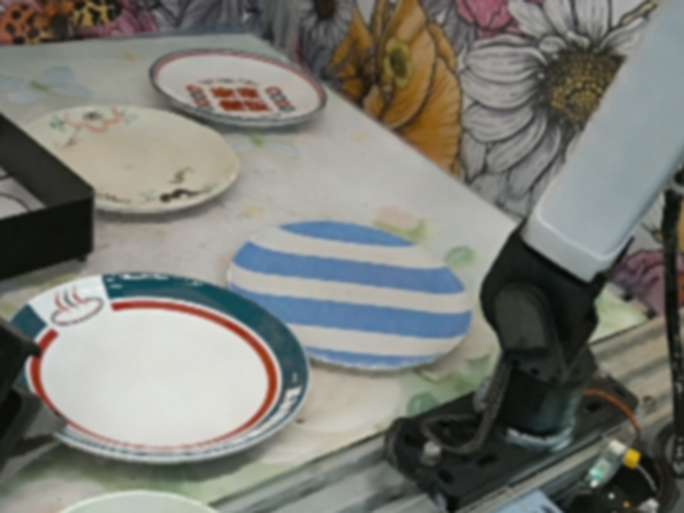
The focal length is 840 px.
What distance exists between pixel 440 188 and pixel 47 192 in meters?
0.399

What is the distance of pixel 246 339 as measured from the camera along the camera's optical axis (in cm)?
60.9

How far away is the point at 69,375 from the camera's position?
54.3 cm

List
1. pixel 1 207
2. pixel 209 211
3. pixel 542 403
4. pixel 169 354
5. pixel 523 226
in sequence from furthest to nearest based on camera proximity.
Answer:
pixel 209 211 > pixel 1 207 > pixel 169 354 > pixel 542 403 > pixel 523 226

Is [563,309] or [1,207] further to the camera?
[1,207]

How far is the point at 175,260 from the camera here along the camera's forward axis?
69.6cm

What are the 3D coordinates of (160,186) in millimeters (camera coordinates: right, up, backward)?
(-164, 63, -774)

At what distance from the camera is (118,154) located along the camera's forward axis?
2.658 feet

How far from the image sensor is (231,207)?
783 mm

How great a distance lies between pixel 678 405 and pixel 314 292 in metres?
0.289

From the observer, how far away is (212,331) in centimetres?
61.5

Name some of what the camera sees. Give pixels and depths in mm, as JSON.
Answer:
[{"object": "black wire dish rack", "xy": [67, 190], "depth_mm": 659}, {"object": "white plate", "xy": [114, 335], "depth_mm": 590}]

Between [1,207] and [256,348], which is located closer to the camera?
[256,348]

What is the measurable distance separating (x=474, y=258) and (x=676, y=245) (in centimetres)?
25.8

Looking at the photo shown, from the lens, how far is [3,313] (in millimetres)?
603

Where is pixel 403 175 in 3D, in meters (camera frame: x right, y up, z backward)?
(0.066, 0.086, -0.903)

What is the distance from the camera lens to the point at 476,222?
0.845 metres

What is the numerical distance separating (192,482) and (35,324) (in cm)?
15.7
